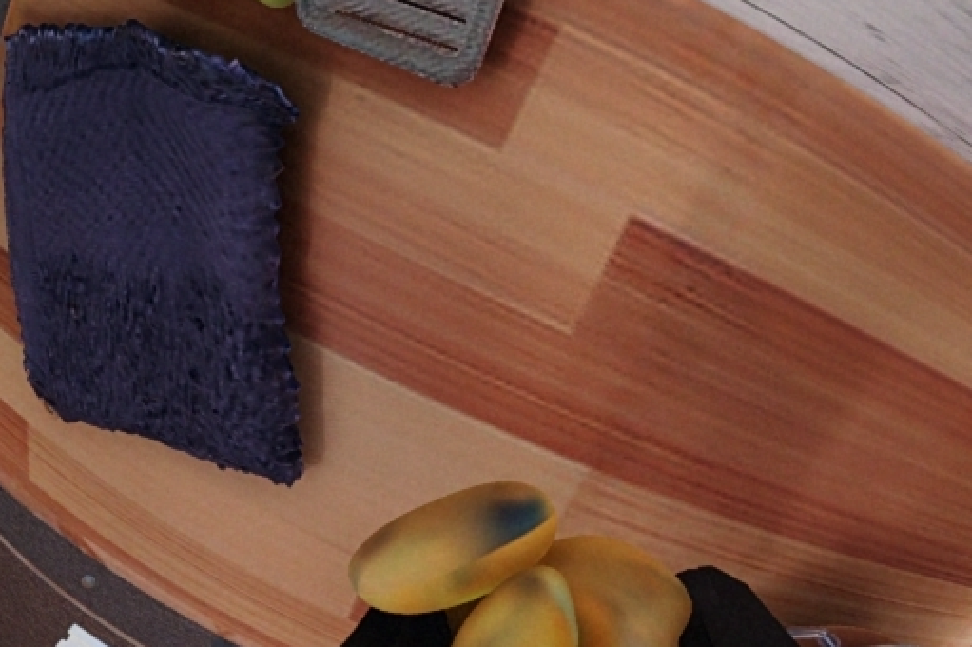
(1) How far to go forward till I'm level with the purple cloth at <158, 198> (mm)?
Solution: Close to 51 millimeters.
(2) do i go right to grab the purple cloth at <158, 198>? Answer yes or no.
Solution: no
(3) The purple cloth at <158, 198>: how far above or below the gripper axis, as the wrist camera sees it (mm)?
Solution: You need 62 millimeters up.
